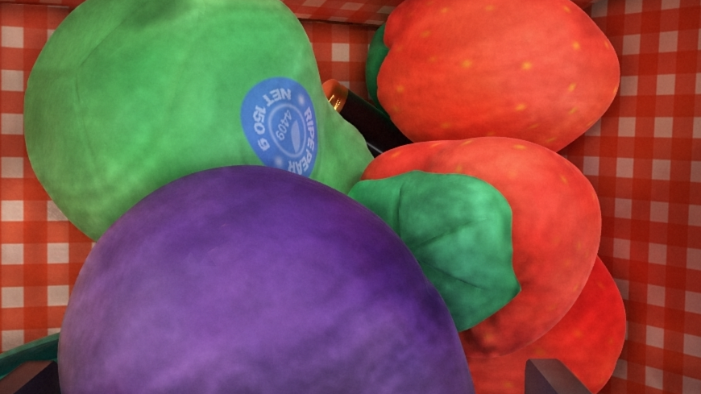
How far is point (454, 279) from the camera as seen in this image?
6.61 inches

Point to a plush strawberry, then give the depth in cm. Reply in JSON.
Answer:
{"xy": [437, 76], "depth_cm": 20.0}

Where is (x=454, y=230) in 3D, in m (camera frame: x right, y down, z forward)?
(0.020, 0.006, 0.166)

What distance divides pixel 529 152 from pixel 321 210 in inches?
1.88

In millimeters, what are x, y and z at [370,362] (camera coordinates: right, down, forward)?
(3, 25, 134)

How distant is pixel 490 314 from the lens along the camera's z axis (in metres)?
0.168

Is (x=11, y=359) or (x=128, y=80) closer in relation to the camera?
(x=128, y=80)

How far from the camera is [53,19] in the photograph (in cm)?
21.3

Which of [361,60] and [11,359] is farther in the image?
[361,60]

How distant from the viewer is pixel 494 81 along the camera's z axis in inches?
7.58

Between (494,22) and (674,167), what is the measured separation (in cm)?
6.2

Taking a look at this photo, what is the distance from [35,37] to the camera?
211mm

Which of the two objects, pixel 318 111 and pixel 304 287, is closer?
pixel 304 287

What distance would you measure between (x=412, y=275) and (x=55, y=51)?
0.288 ft

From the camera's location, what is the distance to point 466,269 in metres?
0.165

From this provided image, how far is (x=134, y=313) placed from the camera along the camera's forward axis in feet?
0.431

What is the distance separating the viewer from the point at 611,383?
23.5 cm

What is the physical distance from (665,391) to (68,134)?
0.157 meters
